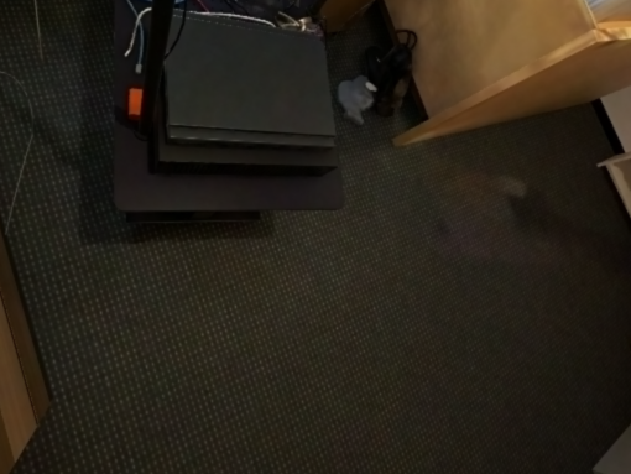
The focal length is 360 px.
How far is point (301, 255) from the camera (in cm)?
167.7
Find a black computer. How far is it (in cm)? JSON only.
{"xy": [208, 87], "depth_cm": 77.3}
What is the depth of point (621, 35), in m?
1.248
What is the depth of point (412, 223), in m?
1.964
